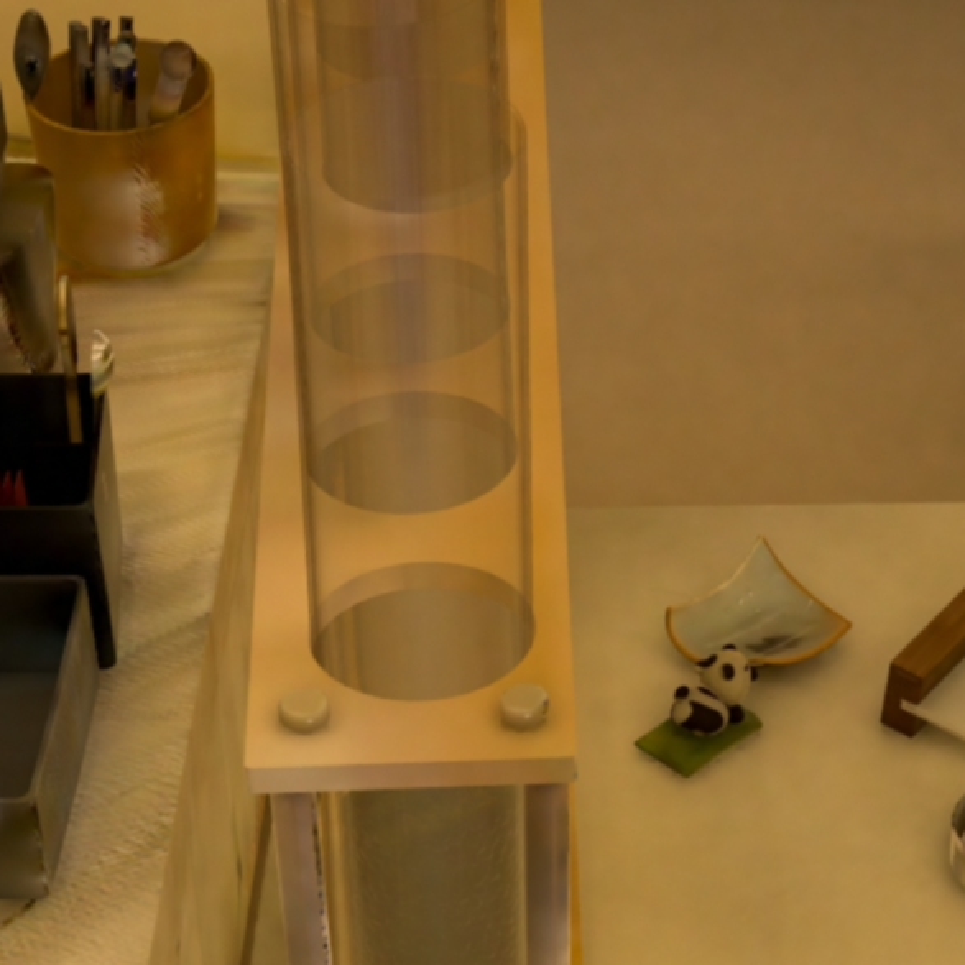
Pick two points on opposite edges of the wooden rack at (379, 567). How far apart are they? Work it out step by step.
True size ≈ 14.3 cm
Endpoints: (254, 572), (566, 560)
Apparent size = √((566 − 254)² + (572 − 560)²) = 312 px
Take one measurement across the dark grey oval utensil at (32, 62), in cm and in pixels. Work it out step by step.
True size ≈ 5.5 cm
Endpoints: (32, 8), (32, 101)
Apparent size = 101 − 8 = 93 px
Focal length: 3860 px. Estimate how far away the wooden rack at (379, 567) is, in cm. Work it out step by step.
Depth = focal length × true size / apparent size = 3860 × 14.3 / 312 = 176.9 cm
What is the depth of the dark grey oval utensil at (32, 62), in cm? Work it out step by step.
Depth = focal length × true size / apparent size = 3860 × 5.5 / 93 = 228.3 cm
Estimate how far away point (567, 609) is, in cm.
174.3
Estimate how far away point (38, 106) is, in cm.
228.2
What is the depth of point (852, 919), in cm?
216.9
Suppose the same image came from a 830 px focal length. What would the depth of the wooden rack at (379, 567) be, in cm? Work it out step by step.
Depth = focal length × true size / apparent size = 830 × 14.3 / 312 = 38.0 cm
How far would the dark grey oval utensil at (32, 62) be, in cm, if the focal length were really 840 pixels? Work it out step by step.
Depth = focal length × true size / apparent size = 840 × 5.5 / 93 = 49.7 cm
